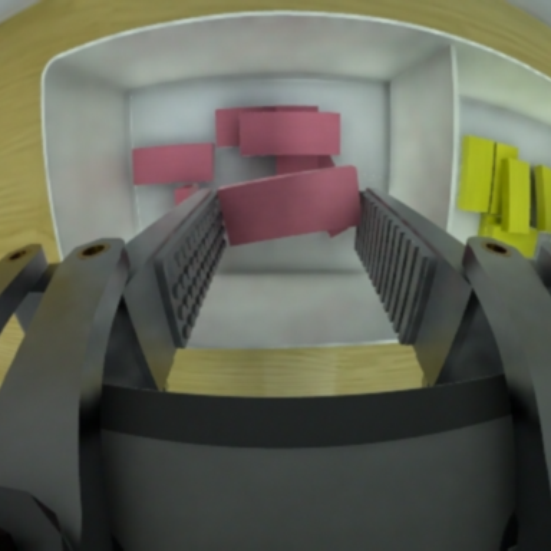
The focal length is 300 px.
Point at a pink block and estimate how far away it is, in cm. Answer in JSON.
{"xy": [260, 208], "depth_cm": 9.5}
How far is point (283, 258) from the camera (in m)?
0.170
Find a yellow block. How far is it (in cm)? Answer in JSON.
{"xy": [541, 171], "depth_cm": 13.7}
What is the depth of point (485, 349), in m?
0.044
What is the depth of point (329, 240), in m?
0.167
